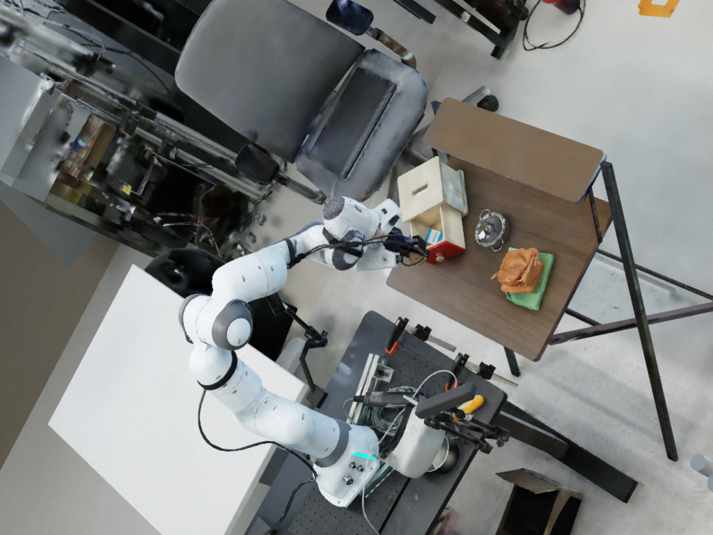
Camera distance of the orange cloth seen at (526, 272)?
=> 3.8 m.
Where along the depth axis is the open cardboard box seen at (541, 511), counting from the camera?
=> 4.3 m.
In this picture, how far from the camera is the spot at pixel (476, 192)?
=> 4.1 m.
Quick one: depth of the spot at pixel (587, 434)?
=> 4.4 m.
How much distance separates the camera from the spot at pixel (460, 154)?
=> 4.0 m.
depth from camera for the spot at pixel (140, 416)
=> 4.8 m.
